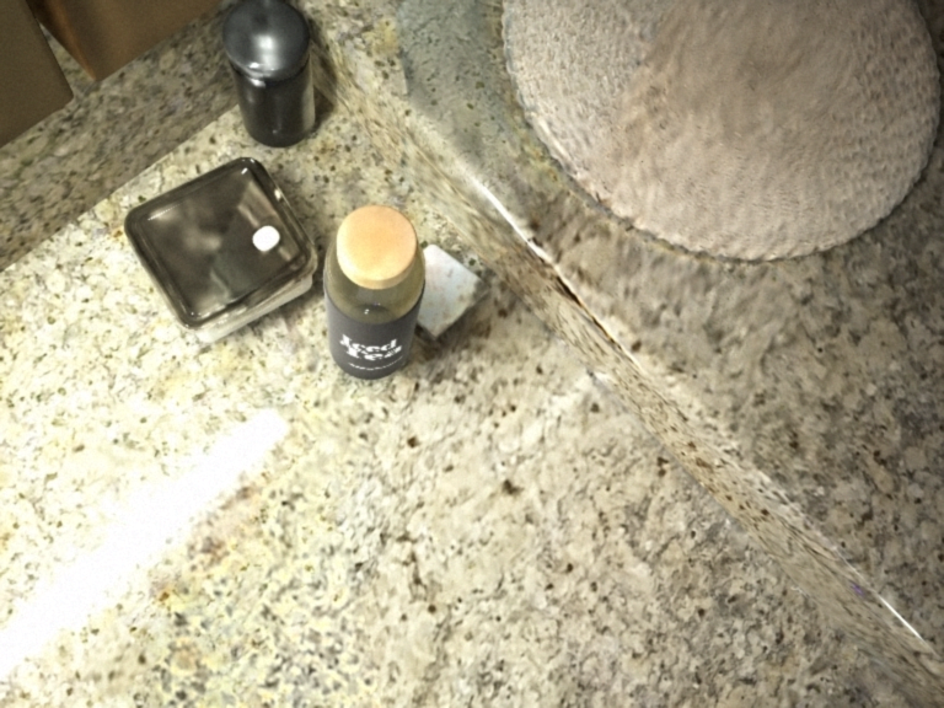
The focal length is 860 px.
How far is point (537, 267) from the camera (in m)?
0.675
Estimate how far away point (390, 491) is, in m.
0.717
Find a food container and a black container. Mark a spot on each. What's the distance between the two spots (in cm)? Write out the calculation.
Food container: pixel (214, 228), depth ≈ 68.3 cm
Black container: pixel (287, 97), depth ≈ 70.5 cm
Offset in the image plane ≈ 12.3 cm
Depth offset = 70.5 − 68.3 = 2.2 cm
Total distance = √(offset in the image plane² + depth offset²) = √(12.3² + 2.2²) = 12.5 cm
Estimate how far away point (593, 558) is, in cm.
72.5
